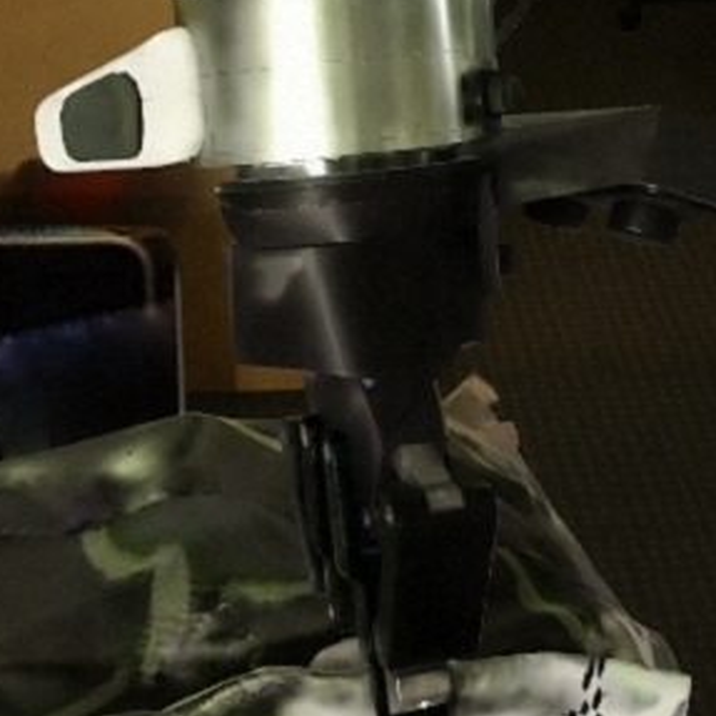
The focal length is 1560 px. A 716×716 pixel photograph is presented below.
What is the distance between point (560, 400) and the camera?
91.36 inches

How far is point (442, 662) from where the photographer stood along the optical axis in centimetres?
43.6

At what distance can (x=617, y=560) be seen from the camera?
6.775 ft

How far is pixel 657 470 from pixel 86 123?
1849 millimetres

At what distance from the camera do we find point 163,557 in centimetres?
57.8

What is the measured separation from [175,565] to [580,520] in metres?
1.60

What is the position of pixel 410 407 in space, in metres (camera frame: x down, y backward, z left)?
(0.013, -0.416, -0.014)

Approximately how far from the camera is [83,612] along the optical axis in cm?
57.3

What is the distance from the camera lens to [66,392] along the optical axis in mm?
1926

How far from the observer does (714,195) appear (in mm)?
410

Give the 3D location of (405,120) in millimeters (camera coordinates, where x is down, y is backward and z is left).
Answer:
(-60, -399, -12)

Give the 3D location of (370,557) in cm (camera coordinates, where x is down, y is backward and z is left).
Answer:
(5.6, -43.5, -0.4)

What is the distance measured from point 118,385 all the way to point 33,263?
19.1 cm

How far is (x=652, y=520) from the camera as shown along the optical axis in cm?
212.8

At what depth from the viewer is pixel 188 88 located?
0.41 metres

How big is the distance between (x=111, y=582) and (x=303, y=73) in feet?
0.82
